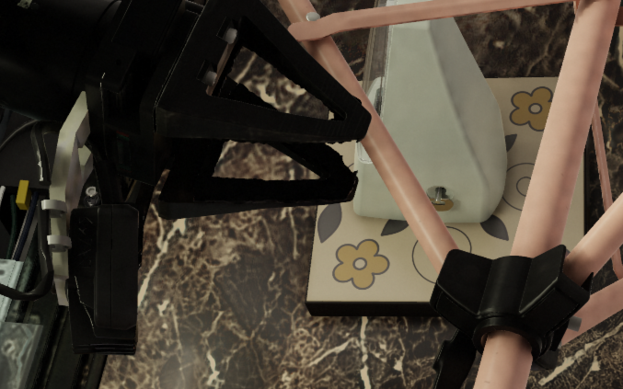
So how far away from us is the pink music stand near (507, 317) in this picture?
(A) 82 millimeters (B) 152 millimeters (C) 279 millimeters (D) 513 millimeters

D

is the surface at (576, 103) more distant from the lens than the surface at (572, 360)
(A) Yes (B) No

B

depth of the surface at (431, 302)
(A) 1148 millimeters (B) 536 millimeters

B

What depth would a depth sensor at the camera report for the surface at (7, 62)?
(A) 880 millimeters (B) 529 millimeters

B

